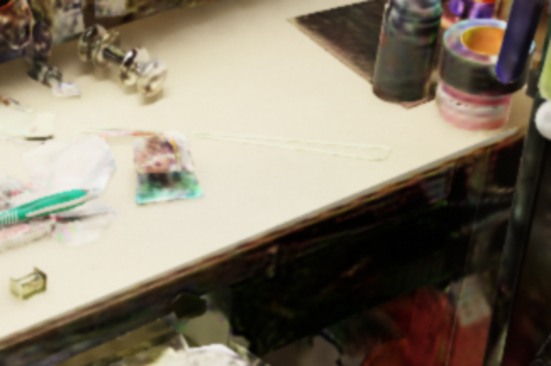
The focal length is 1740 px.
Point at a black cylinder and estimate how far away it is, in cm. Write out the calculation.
Pixel: (411, 70)
Edge pixels: (379, 42), (435, 51)
Size in pixels = √((435 − 379)² + (51 − 42)²) = 57 px
Physical size ≈ 8.3 cm
Distance from the camera = focal length × physical size / size in pixels = 1740 × 8.3 / 57 = 253.4 cm
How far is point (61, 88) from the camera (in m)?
2.66
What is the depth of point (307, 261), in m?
2.46
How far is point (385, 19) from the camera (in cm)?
259.9
